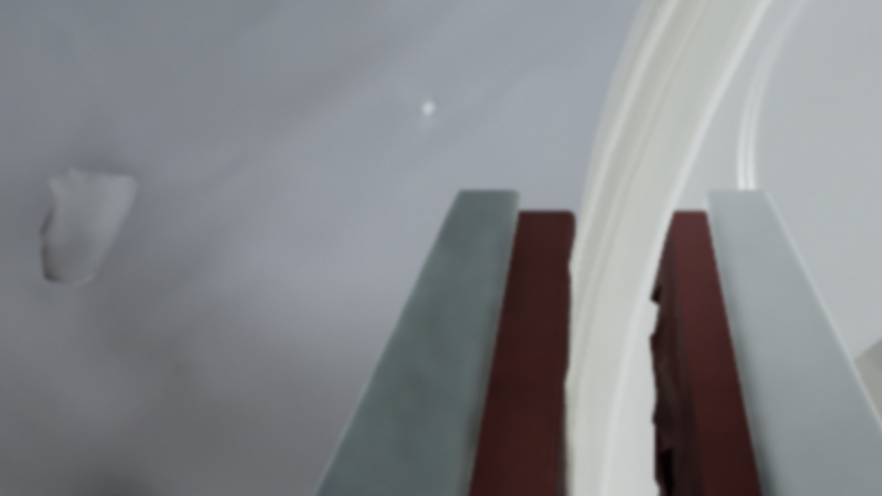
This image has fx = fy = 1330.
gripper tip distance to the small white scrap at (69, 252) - 10.8 cm.
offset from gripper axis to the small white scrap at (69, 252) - 6.6 cm left, 2.7 cm down.
